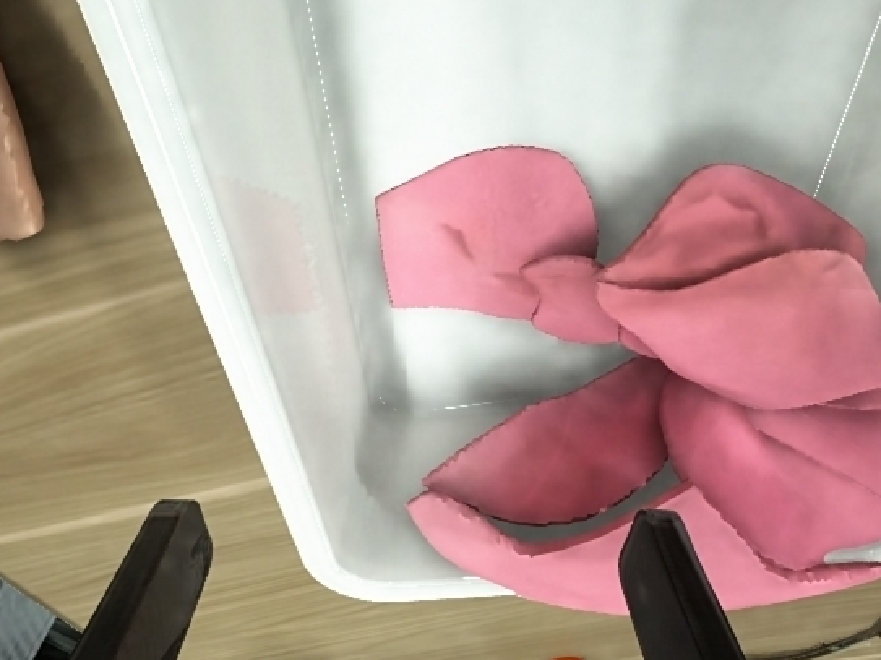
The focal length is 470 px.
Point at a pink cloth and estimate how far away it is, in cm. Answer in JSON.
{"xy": [743, 349], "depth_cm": 17.7}
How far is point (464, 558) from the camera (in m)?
0.199
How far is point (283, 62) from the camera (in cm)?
16.0
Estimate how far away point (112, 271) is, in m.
0.234
